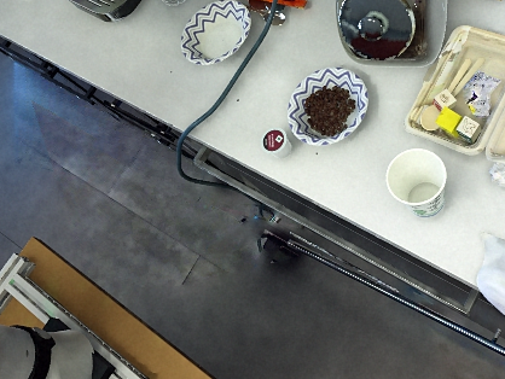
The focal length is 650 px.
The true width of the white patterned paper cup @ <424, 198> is 10.4cm.
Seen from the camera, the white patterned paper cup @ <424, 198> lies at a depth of 105.6cm.
